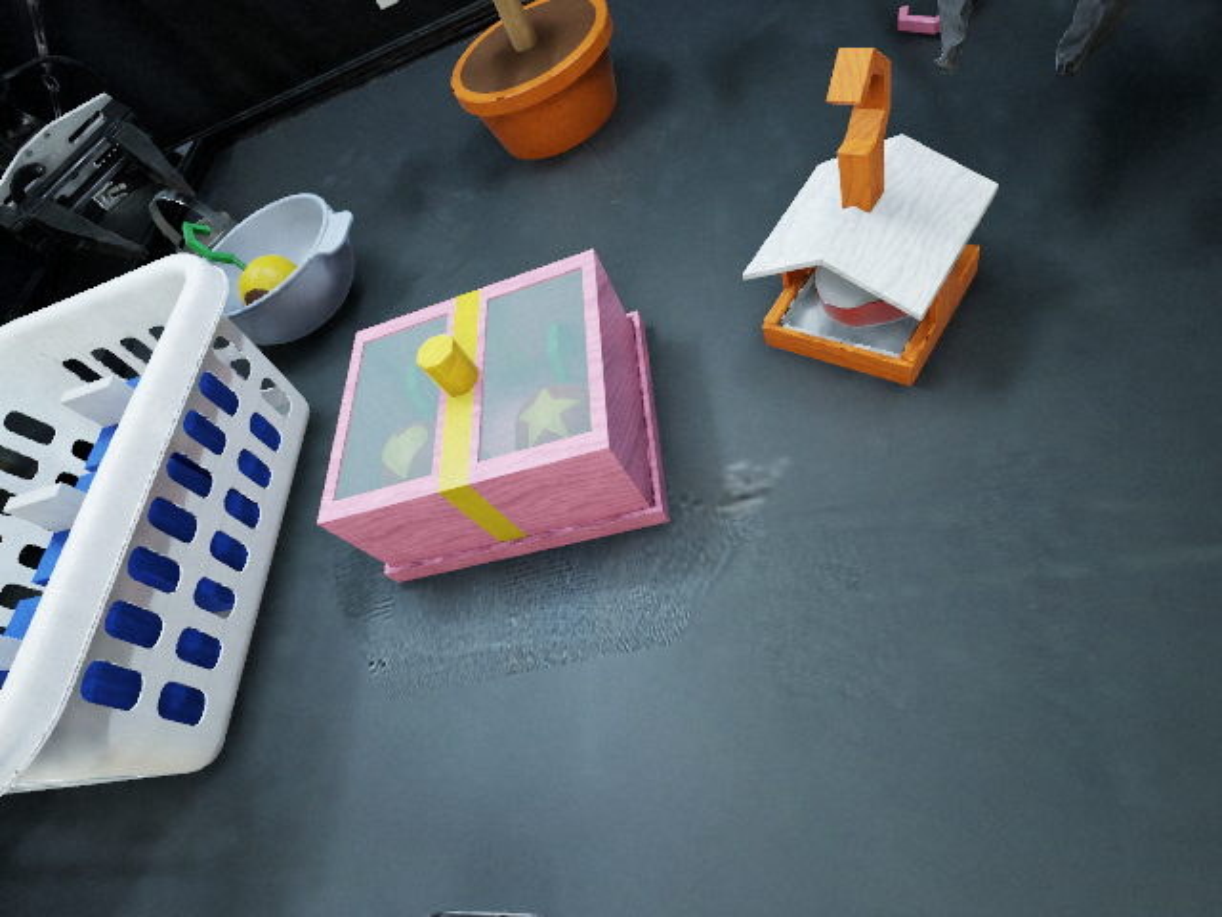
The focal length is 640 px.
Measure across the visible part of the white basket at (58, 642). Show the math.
Physical size: about 26.3 cm
Edge pixels: (154, 262), (154, 777)
Apparent size = 777 - 262 = 515 px
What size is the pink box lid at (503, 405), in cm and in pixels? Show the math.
Physical size: about 14.8 cm
Edge pixels: (332, 445), (637, 374)
Apparent size = sqrt((637 - 332)^2 + (445 - 374)^2) = 313 px
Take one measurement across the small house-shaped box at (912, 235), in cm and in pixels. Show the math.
Physical size: about 8.5 cm
Edge pixels: (802, 188), (977, 263)
Apparent size = sqrt((977 - 802)^2 + (263 - 188)^2) = 190 px
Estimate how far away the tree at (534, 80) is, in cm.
46.8
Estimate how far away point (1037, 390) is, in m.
0.262
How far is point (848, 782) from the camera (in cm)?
21.8
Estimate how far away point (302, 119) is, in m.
0.695
